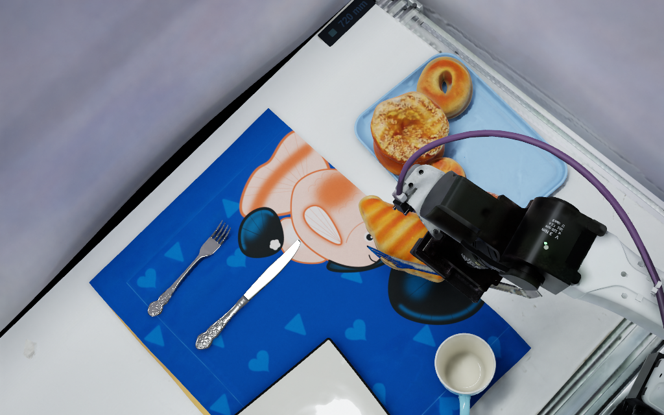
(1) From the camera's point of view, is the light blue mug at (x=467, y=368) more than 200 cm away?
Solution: No.
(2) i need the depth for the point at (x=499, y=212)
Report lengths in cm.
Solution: 80 cm.
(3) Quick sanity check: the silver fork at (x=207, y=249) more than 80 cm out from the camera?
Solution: Yes.
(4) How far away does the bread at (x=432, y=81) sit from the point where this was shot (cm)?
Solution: 134 cm.
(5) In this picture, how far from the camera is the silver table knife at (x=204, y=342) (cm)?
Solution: 128 cm.
